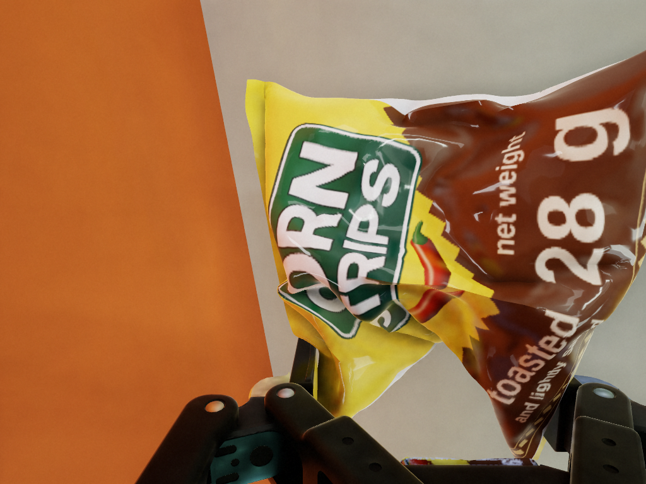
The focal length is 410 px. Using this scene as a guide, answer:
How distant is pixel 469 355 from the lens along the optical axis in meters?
0.117

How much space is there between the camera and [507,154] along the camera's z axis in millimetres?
103

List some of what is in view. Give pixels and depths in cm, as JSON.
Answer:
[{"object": "chips bag", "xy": [359, 193], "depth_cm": 11.7}]

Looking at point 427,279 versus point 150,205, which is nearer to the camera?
point 427,279

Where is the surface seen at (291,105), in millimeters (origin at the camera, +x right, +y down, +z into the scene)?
(-10, -43, 129)

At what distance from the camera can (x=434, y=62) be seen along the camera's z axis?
162mm

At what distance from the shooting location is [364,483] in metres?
0.075

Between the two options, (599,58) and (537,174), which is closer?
(537,174)

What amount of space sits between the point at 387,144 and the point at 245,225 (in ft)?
0.458

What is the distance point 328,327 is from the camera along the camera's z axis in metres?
0.122

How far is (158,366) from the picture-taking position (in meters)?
0.188

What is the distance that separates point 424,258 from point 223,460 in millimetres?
72

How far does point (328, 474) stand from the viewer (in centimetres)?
8.3

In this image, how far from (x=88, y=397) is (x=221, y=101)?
155mm

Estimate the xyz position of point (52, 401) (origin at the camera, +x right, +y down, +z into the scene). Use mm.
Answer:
(-97, 57, 149)

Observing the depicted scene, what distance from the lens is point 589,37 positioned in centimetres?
13.5

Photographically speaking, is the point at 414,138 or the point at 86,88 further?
the point at 86,88

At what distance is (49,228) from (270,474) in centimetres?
11.4
